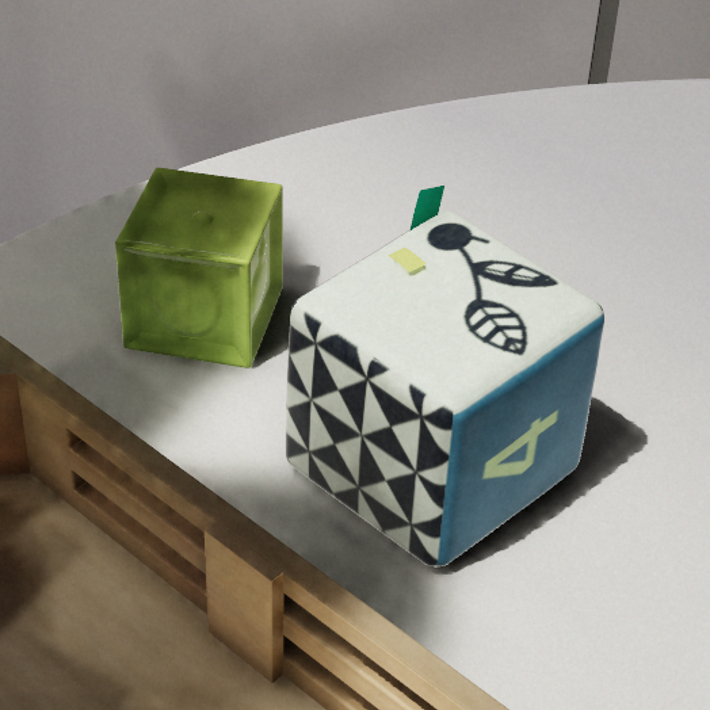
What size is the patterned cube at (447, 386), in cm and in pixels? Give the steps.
Real size ≈ 11.4 cm
Opposite edges: (317, 287), (565, 476)
Size in pixels = √((565 − 317)² + (476 − 287)²) = 312 px
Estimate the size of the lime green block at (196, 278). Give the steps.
Real size ≈ 7.5 cm
Opposite edges: (186, 358), (211, 174)
Size in pixels = √((211 − 186)² + (358 − 174)²) = 186 px
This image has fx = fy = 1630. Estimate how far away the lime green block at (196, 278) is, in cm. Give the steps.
Distance = focal length × real size / size in pixels = 1630 × 7.5 / 186 = 65.7 cm
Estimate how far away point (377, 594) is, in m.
0.557
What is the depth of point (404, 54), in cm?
113.0
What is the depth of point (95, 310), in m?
0.678
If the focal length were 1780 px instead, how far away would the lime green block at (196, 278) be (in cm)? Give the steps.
Distance = focal length × real size / size in pixels = 1780 × 7.5 / 186 = 71.8 cm
